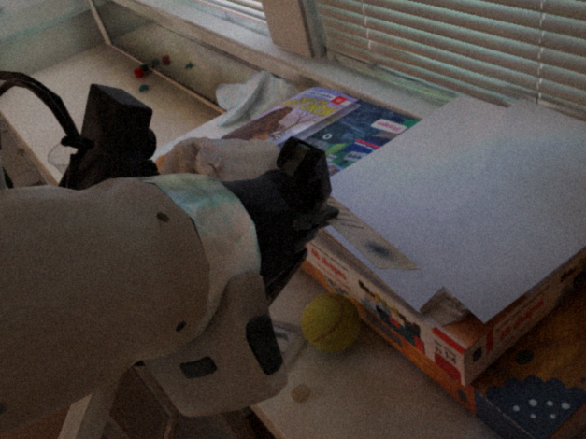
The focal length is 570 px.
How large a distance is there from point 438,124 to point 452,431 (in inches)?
14.15

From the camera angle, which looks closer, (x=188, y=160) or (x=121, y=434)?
(x=188, y=160)

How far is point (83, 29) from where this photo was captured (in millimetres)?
2186

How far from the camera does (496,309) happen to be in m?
0.455

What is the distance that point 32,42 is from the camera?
2.113 metres

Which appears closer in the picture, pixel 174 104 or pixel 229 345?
pixel 229 345

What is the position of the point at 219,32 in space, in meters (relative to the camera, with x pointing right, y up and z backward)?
(-0.153, 0.395, -1.242)

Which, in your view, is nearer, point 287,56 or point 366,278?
point 366,278

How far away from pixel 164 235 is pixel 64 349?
0.224ft

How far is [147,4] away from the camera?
150.9cm

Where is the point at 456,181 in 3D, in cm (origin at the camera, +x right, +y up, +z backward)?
(17.2, 4.0, -58.7)

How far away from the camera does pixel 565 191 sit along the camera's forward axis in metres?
0.534

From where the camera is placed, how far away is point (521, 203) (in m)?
0.538

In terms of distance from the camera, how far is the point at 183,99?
1705mm

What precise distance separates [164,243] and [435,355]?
0.327 metres

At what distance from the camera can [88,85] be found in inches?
76.78

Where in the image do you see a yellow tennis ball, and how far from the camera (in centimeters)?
[342,318], 57.6 centimeters

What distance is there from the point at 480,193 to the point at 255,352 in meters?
0.361

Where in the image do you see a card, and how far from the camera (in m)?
(358,233), 0.457 m
